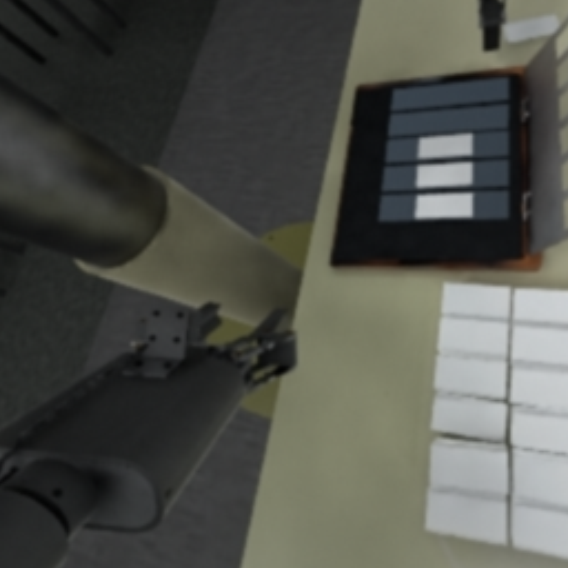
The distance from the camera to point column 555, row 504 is 30.2 cm.
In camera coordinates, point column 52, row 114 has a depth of 44.5 cm.
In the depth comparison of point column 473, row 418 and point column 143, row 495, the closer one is point column 143, row 495.
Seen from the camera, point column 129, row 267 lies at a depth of 53.7 cm.
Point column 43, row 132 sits 42.6 cm from the camera.
